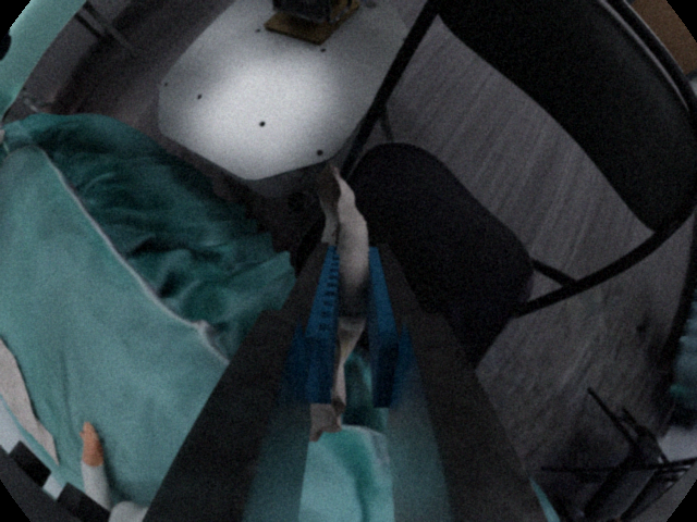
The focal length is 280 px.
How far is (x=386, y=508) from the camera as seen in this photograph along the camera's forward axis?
0.867 ft

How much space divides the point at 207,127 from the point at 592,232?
4.611 ft

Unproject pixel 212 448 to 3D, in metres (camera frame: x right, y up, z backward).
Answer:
(-0.011, -0.015, -0.018)

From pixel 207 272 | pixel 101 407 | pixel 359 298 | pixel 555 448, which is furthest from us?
pixel 555 448

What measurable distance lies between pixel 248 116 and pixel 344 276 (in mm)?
567

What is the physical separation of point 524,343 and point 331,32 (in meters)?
1.147

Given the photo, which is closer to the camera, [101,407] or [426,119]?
[101,407]

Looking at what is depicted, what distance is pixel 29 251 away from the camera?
0.814 feet

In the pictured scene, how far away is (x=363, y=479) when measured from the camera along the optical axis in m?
0.288

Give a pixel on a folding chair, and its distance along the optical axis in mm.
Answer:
(609, 113), 214 mm

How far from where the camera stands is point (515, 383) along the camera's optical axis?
87.9 centimetres

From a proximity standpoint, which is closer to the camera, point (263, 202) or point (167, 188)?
point (167, 188)

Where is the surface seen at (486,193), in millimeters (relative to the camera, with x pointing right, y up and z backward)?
(483, 239, -895)

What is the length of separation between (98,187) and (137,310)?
0.871 feet

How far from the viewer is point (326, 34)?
49.6 centimetres

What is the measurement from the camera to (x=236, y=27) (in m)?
0.515

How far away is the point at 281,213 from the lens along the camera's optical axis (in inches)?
35.42

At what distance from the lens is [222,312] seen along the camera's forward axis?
46.1cm
